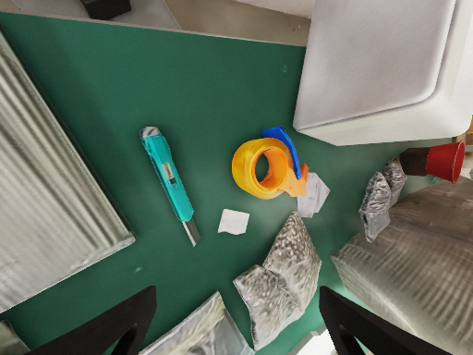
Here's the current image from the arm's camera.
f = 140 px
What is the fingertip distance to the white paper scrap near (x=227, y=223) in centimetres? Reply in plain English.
Close to 19.6 centimeters.
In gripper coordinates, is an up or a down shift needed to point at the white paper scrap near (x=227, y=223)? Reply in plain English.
To aim directly at the white paper scrap near (x=227, y=223), the end effector must shift, in its own frame, down.
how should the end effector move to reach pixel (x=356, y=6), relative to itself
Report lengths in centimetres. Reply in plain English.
18.4 centimeters right, 31.7 centimeters up and 16.1 centimeters forward in the gripper frame.
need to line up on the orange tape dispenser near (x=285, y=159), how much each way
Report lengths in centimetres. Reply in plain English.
Shift 8.5 centimeters right and 8.5 centimeters up.
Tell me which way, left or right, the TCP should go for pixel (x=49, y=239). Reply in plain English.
Easy: left.
